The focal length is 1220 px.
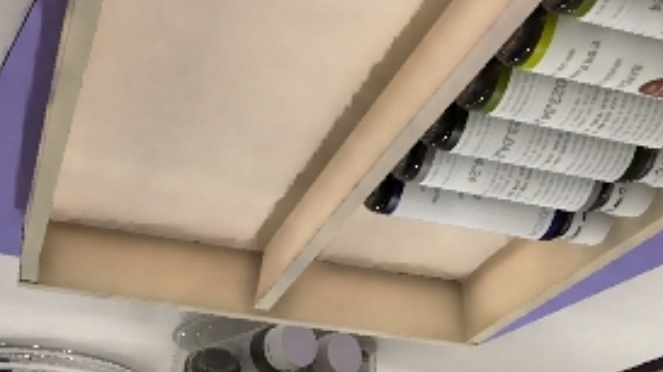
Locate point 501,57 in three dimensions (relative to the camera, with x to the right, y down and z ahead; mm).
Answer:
(40, -30, 288)

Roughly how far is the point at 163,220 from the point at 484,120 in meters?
0.165

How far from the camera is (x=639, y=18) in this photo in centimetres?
26.4

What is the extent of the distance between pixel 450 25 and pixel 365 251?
7.01 inches

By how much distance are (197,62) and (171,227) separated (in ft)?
0.404

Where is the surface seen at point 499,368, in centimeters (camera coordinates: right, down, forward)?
(8.7, 9.4, 62.3)

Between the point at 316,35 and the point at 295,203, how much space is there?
0.370ft

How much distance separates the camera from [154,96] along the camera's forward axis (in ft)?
1.187

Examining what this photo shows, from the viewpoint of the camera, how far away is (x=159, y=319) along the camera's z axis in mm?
572

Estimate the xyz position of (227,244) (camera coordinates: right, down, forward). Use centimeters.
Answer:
(-3.9, 2.2, 46.5)

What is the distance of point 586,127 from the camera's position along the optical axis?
312 millimetres

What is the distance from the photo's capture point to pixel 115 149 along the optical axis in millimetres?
396

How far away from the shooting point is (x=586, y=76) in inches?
11.33

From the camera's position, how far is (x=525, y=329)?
0.561 m

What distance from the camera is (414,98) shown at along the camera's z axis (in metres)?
0.317

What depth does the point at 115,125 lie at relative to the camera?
1.248 feet
